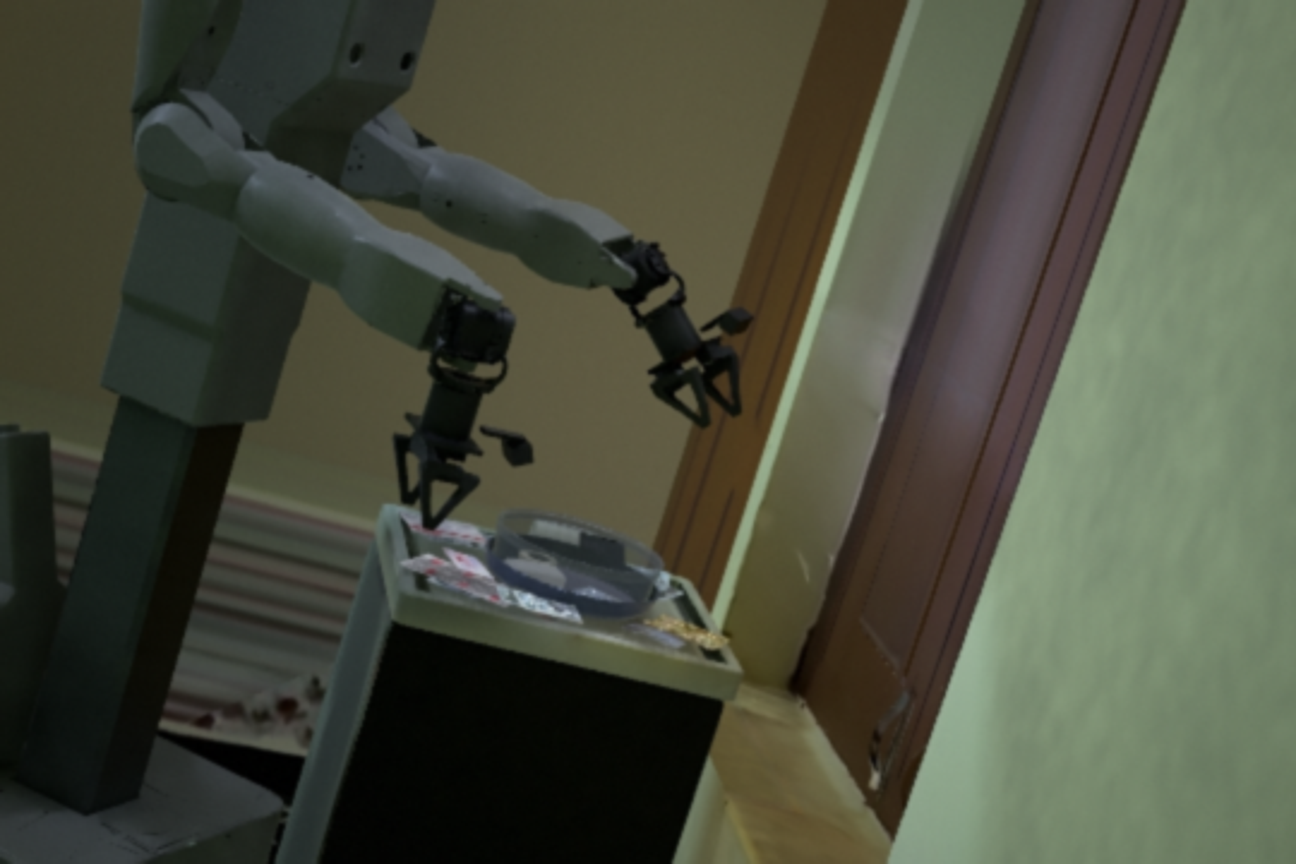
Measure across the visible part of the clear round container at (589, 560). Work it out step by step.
Real size ≈ 17.9 cm
Opposite edges: (497, 528), (655, 581)
Size in pixels = √((655 - 497)² + (581 - 528)²) = 167 px
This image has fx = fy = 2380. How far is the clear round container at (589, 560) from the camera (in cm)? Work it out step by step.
Distance = focal length × real size / size in pixels = 2380 × 17.9 / 167 = 255.1 cm
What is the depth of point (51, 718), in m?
3.055
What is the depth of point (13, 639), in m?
3.075
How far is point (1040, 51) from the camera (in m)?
2.711
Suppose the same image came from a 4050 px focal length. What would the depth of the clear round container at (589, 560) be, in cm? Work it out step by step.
Distance = focal length × real size / size in pixels = 4050 × 17.9 / 167 = 434.1 cm
